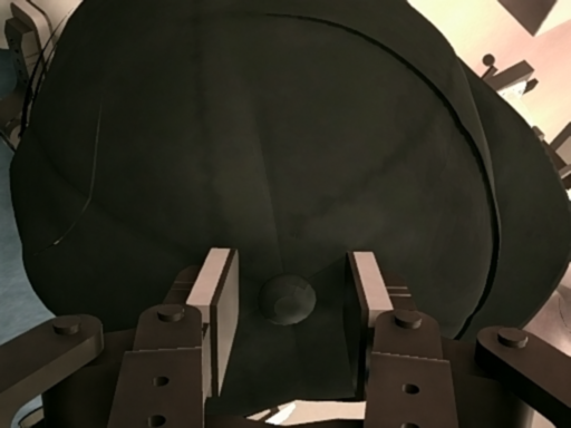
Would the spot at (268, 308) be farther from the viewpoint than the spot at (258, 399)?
No.
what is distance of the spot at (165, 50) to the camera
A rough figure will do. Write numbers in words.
Seventeen centimetres.
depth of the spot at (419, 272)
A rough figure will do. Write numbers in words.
Sixteen centimetres.
